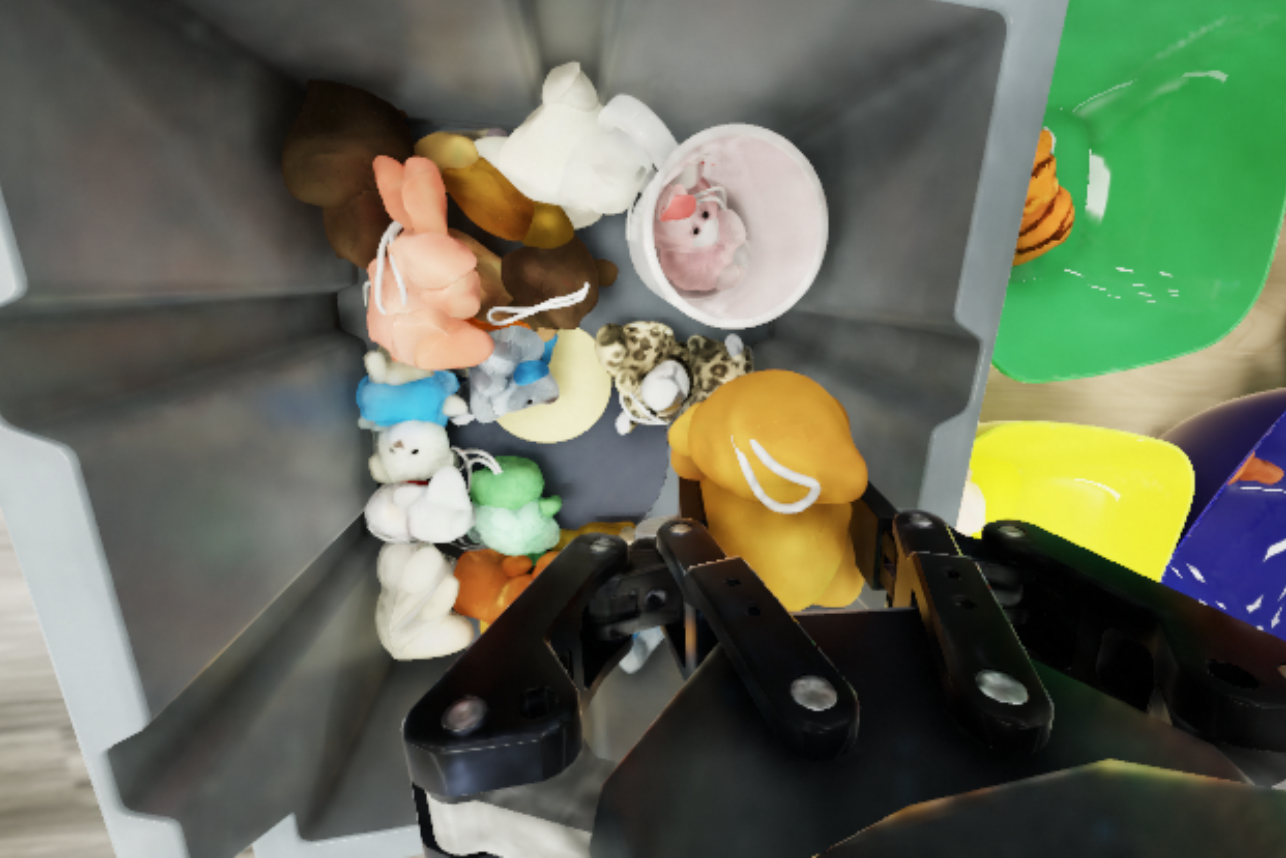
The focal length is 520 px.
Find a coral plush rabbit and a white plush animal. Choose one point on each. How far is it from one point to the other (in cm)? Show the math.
Coral plush rabbit: pixel (421, 324), depth ≈ 20.0 cm
White plush animal: pixel (411, 506), depth ≈ 26.9 cm
Difference in the image plane ≈ 9.3 cm
Depth difference = 26.9 - 20.0 = 6.9 cm
Total distance = sqrt(difference in the image plane^2 + depth difference^2) = sqrt(9.3^2 + 6.9^2) = 11.6 cm
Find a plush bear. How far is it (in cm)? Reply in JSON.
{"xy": [398, 423], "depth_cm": 25.9}
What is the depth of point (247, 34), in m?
0.169
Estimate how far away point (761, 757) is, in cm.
6.7
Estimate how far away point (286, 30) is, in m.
0.165
